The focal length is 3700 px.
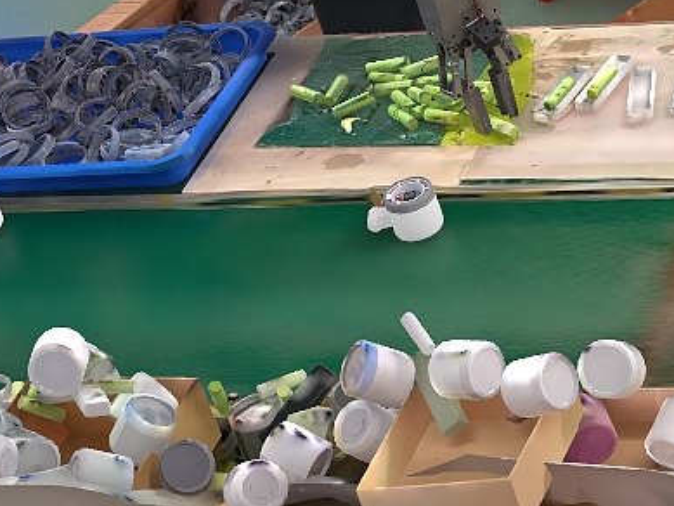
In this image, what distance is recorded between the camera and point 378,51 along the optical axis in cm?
453.5

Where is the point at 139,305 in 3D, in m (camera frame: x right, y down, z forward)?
(-0.225, 0.060, 4.232)

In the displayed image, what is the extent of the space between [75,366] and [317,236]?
49.7 centimetres

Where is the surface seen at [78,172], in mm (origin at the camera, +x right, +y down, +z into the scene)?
(-308, -96, 4429)

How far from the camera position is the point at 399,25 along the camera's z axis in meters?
4.75

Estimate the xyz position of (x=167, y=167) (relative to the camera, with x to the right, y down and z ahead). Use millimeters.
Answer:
(-200, -101, 4377)

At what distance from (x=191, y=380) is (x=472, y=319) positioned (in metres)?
0.32

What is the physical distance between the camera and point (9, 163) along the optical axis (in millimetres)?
4507

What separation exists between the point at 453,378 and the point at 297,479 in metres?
0.23

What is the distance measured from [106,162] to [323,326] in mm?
487

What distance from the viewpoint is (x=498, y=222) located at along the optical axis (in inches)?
163.36

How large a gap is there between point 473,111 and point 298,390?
0.54 m

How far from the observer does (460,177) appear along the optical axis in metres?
4.24

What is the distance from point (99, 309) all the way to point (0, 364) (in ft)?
0.43

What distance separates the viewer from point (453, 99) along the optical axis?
4.36 metres

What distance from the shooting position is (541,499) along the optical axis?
3.59 m

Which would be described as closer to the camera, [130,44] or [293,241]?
[293,241]

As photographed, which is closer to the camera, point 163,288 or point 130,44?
point 163,288

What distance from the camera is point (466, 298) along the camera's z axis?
4040 millimetres

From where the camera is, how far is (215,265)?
4254 mm
